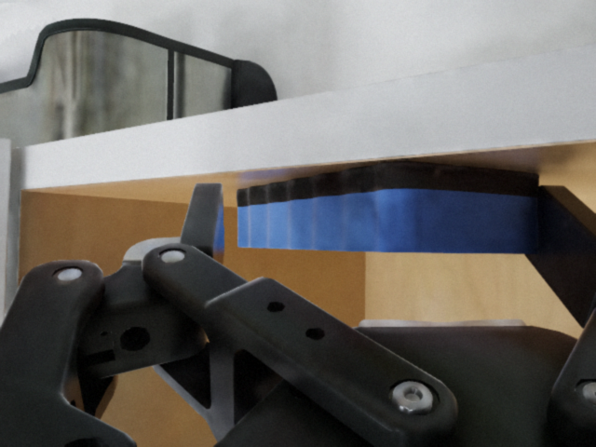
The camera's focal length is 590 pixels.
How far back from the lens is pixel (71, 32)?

0.440 metres

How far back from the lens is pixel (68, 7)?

0.822 metres

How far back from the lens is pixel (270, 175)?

0.178 metres

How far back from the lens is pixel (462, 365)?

0.092 metres

